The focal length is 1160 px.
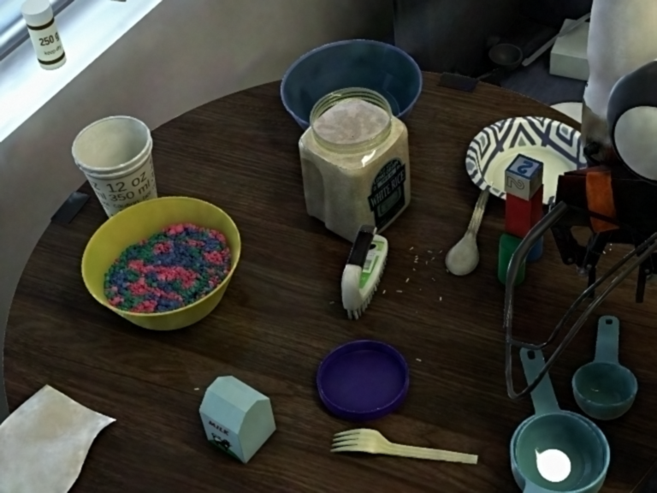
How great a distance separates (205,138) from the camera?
1493 millimetres

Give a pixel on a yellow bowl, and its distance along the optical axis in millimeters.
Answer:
(182, 212), 1335 millimeters

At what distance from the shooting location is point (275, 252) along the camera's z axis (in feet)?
4.418

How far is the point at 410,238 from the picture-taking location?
52.78 inches

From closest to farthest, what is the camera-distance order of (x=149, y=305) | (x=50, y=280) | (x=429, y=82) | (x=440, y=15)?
(x=149, y=305)
(x=50, y=280)
(x=429, y=82)
(x=440, y=15)

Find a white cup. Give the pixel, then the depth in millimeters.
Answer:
(114, 160), 1383 millimeters

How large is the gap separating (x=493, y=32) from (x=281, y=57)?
0.470 meters

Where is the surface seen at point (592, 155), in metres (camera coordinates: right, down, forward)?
(0.235, -0.081, 1.031)

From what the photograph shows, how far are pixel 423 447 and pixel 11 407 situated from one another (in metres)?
0.440

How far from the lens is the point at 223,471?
1.153m

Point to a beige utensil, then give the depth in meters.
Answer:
(374, 442), 1.143 meters

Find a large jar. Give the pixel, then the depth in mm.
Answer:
[340,150], 1249 mm

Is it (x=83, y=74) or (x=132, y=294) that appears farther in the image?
(x=83, y=74)

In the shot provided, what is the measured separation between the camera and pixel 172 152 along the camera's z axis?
1.480m

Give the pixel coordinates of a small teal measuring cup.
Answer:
(604,397)

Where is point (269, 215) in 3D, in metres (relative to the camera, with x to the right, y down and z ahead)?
(-0.071, -0.037, 1.388)

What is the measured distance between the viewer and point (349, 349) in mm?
1230

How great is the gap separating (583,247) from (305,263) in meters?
0.337

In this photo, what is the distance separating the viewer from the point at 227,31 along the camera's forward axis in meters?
2.247

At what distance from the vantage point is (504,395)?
3.876 ft

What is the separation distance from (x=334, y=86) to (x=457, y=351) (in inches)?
17.62

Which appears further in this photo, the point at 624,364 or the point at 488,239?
the point at 488,239

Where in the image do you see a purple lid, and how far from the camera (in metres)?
(348, 380), 1.209 metres
